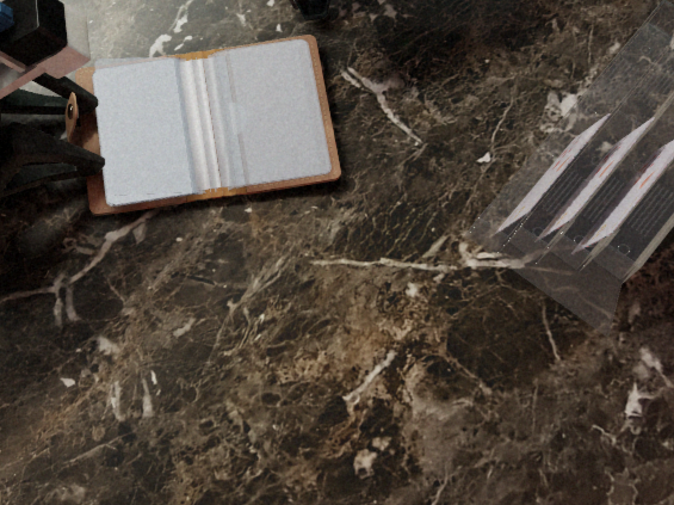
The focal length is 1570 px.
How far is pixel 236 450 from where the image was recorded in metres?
0.898

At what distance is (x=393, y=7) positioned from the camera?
40.34 inches

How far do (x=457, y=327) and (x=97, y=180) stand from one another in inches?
9.29

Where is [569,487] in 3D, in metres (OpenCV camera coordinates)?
(0.129, 0.131, 0.897)

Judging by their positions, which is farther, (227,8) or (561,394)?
(227,8)

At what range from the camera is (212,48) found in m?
1.007

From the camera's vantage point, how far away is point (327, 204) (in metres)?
0.964

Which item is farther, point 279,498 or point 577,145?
point 577,145

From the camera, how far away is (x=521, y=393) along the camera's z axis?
3.014 feet

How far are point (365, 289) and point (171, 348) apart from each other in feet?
0.396

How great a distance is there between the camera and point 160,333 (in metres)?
0.925

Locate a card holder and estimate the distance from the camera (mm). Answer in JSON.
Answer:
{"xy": [185, 133], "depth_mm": 971}

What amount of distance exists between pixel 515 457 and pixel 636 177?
175 mm

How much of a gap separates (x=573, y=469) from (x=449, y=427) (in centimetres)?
7.2

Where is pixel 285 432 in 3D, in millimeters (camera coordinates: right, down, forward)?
(-29, 103, 903)

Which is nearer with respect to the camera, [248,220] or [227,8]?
[248,220]

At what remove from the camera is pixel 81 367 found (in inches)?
36.01

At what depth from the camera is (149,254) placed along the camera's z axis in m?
0.946
